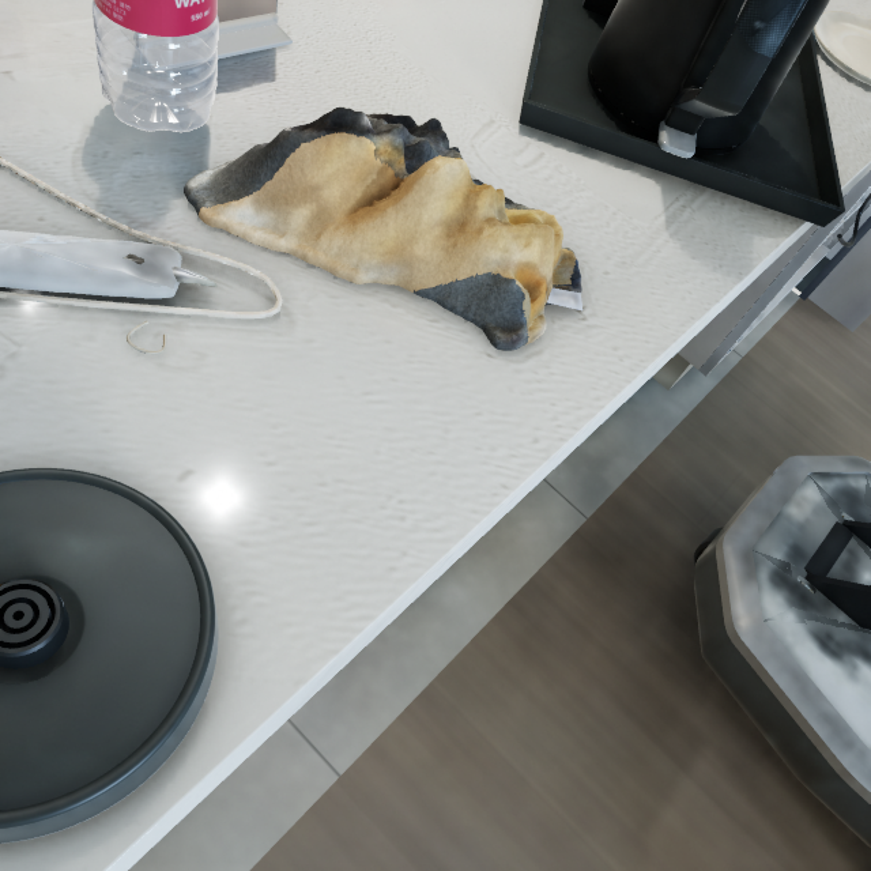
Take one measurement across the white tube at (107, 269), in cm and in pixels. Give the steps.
Actual span ≈ 2.8 cm
Opposite edges: (105, 295), (110, 239)
Apparent span = √((110 - 105)² + (295 - 239)²) = 56 px
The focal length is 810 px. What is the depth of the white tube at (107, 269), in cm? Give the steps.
Depth = focal length · actual span / apparent span = 810 · 2.8 / 56 = 40.5 cm
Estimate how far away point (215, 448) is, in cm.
36.5
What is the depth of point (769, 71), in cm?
53.4
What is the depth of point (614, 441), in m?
1.534
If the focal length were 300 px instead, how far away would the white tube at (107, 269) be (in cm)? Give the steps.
Depth = focal length · actual span / apparent span = 300 · 2.8 / 56 = 15.0 cm
